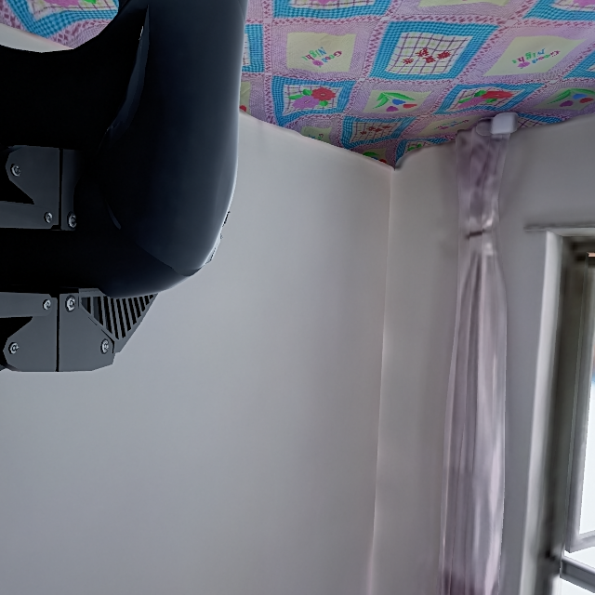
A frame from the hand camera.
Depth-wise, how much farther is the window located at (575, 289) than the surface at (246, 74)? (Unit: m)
roughly 0.422 m

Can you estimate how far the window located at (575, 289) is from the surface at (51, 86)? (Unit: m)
roughly 1.760 m

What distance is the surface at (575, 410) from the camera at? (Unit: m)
roughly 1.583 m

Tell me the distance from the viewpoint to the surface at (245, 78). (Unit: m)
roughly 1.145 m

